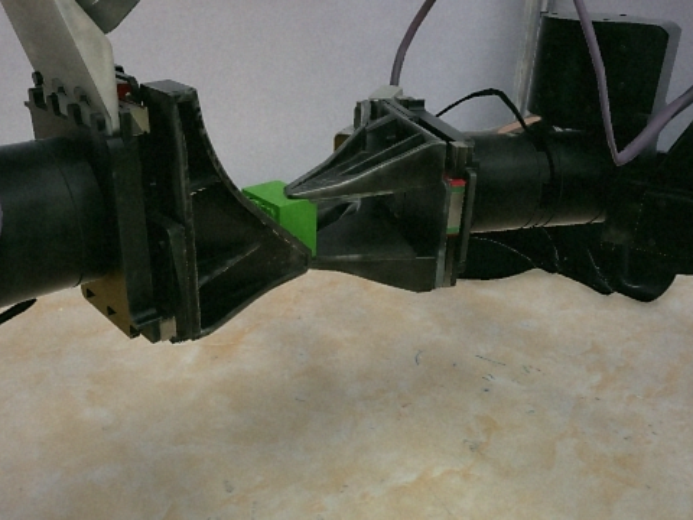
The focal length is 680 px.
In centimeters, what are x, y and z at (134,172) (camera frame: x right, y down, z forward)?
(-7.3, -3.0, 23.3)

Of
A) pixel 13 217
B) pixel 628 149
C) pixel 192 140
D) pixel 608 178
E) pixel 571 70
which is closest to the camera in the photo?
pixel 13 217

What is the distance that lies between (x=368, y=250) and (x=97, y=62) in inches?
6.84

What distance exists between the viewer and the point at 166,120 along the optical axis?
23.4cm

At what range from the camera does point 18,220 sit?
0.221m

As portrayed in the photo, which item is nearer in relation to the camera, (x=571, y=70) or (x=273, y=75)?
(x=571, y=70)

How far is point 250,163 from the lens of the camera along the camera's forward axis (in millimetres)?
808

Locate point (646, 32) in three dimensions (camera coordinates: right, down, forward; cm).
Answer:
(15.2, -11.6, 35.5)

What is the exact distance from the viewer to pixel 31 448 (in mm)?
415

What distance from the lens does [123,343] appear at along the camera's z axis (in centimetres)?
52.4

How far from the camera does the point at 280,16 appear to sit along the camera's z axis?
2.487 feet

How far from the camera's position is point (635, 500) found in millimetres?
401

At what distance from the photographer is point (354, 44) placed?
32.46 inches

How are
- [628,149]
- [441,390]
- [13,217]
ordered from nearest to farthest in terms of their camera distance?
[13,217] → [628,149] → [441,390]

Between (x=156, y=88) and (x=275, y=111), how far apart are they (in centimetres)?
57.8

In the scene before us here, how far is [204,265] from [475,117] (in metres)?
0.771

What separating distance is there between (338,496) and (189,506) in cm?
8.4

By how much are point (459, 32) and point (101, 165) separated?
2.502 ft

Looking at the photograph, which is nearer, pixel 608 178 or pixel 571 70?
pixel 571 70

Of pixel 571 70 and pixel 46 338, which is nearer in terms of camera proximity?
pixel 571 70

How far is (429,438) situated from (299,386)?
100 millimetres

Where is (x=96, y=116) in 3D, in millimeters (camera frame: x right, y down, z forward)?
(-84, -48, 226)

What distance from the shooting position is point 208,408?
1.503ft
